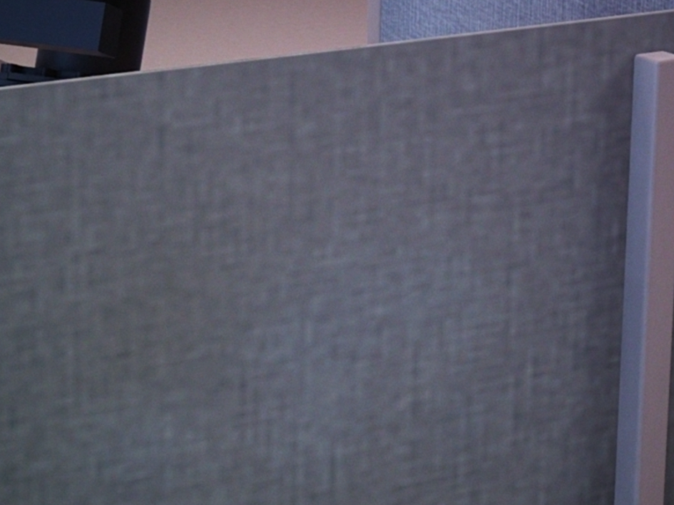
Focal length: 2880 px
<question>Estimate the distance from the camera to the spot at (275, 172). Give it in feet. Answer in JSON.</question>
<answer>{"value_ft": 4.5}</answer>
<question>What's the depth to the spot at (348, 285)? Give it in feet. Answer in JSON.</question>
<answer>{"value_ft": 4.6}</answer>
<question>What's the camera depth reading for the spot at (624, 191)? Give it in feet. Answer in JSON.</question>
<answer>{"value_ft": 4.9}</answer>
